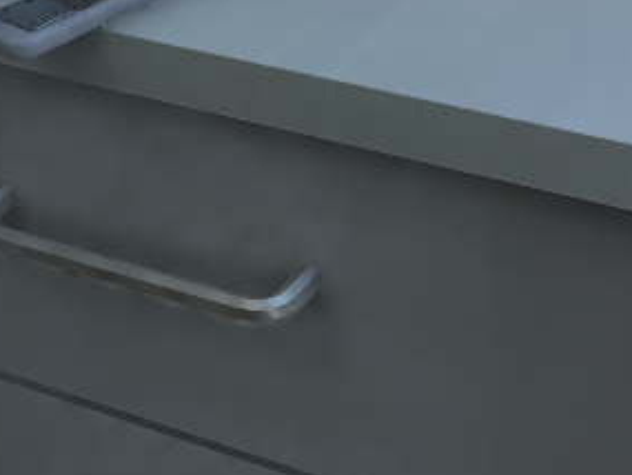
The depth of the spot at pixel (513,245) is 521 mm.
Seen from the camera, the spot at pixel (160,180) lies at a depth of 582 mm.
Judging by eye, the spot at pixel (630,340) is 518 mm from the camera.
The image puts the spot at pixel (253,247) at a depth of 576 mm.
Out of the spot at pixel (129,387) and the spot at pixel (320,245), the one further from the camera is the spot at pixel (129,387).
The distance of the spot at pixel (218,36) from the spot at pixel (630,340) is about 160 mm.
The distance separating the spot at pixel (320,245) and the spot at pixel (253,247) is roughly 28 mm.
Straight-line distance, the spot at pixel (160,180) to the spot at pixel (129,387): 102 mm.
